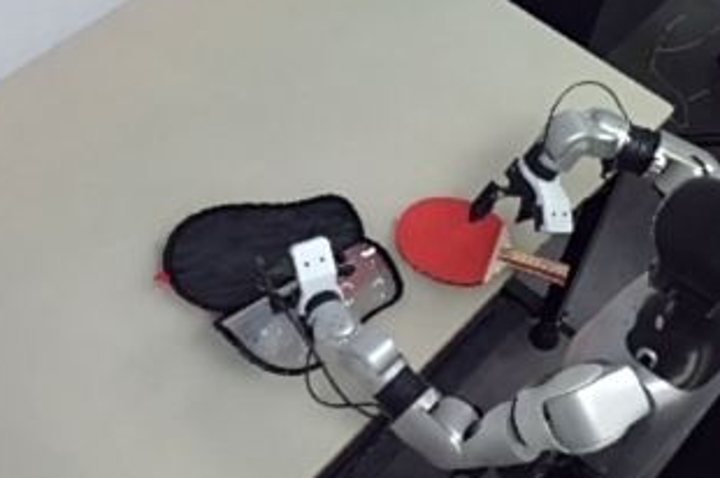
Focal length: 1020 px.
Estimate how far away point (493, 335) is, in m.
2.24
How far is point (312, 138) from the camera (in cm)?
157.4
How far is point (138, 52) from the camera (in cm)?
164.4
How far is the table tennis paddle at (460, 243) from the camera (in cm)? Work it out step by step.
Real size ≈ 25.3 cm
Edge pixels: (397, 222), (565, 278)
Size in the image = √((565 - 397)² + (278 - 222)²) = 177 px
Depth = focal length × real size / size in the image = 1020 × 25.3 / 177 = 145.8 cm
